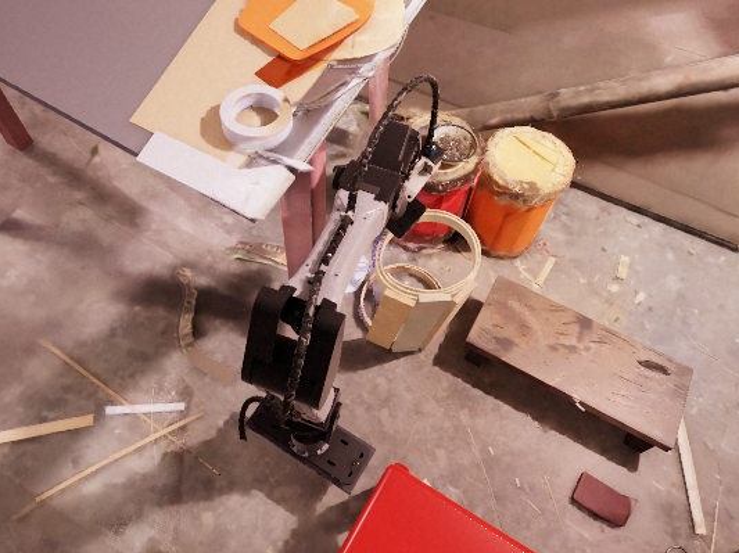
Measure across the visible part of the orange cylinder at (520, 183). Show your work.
Actual size ≈ 29.0 cm
Edges: (498, 260), (536, 129)
Size in pixels = √((536 - 498)² + (260 - 129)²) = 136 px
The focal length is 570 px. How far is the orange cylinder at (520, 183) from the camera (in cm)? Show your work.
Depth = focal length × actual size / size in pixels = 570 × 29.0 / 136 = 121.5 cm
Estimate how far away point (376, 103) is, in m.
1.31
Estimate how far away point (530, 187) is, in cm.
108.4
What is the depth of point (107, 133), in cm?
70.0
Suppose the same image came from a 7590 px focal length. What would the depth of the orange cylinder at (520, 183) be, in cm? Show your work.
Depth = focal length × actual size / size in pixels = 7590 × 29.0 / 136 = 1618.5 cm
